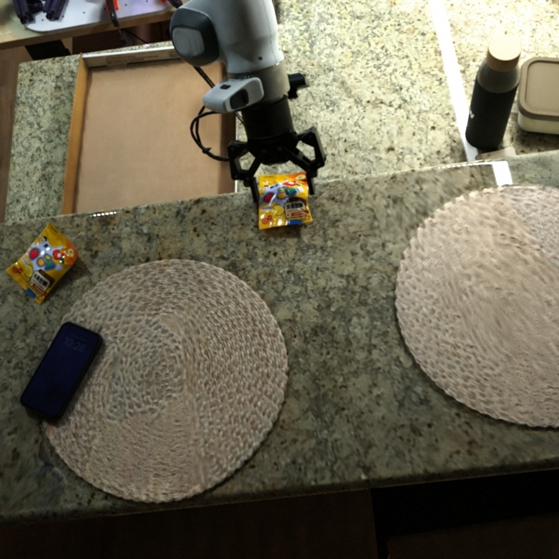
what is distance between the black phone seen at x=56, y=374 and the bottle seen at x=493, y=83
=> 83 centimetres
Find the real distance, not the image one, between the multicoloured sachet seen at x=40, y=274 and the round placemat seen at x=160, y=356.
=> 25 centimetres
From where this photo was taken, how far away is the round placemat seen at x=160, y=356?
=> 110 centimetres
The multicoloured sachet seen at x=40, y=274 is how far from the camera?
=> 116 centimetres
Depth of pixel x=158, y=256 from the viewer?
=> 117 centimetres
